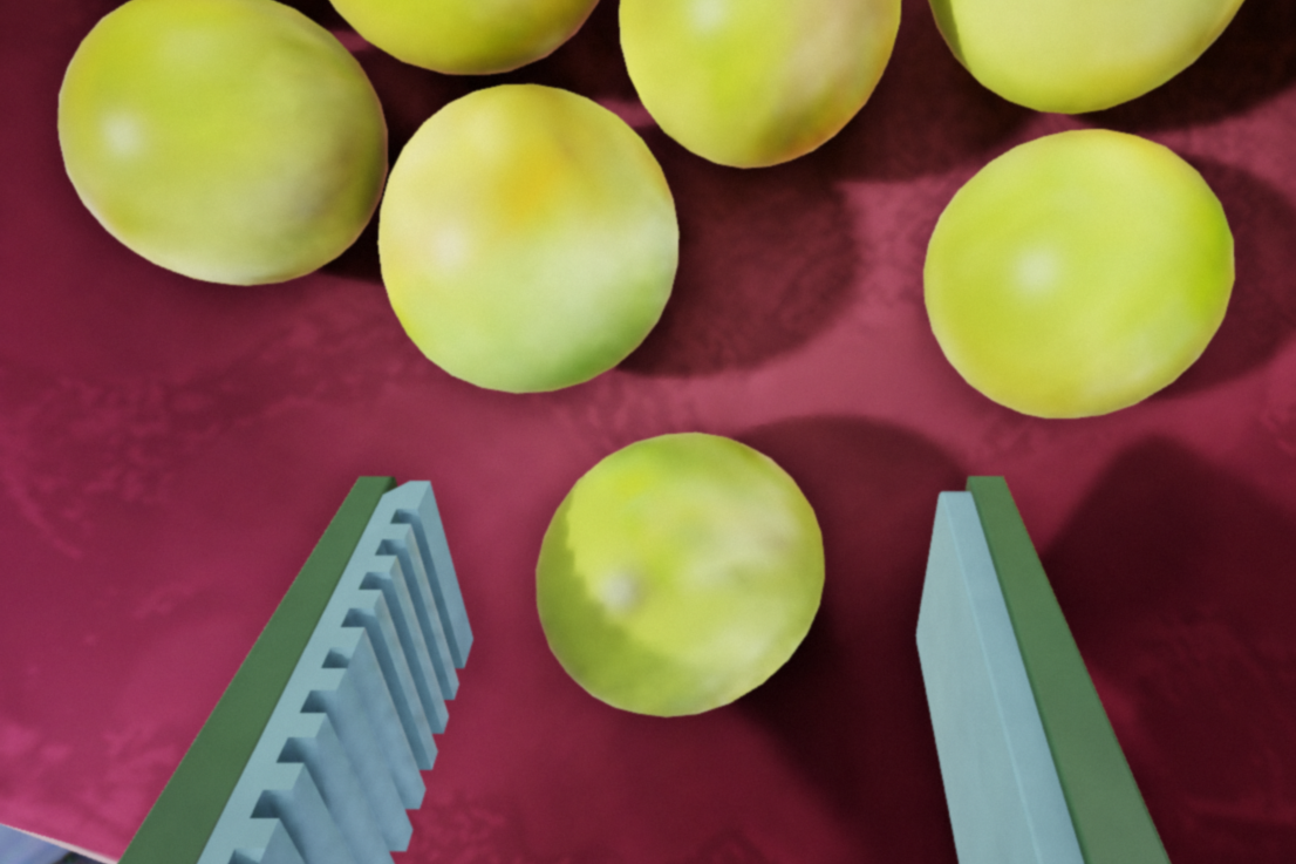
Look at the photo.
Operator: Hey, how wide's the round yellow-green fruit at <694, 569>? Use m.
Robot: Approximately 0.031 m.
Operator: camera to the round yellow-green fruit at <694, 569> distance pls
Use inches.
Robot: Approximately 3.4 in.
